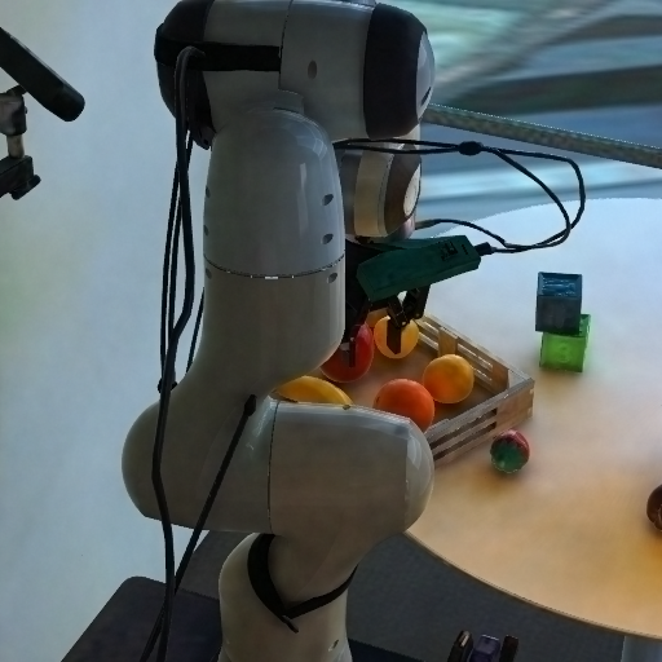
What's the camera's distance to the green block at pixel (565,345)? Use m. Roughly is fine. 2.0
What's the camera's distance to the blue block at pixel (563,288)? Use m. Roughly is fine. 2.0
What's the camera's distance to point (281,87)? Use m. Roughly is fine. 1.2
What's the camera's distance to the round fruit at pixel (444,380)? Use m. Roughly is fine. 2.0
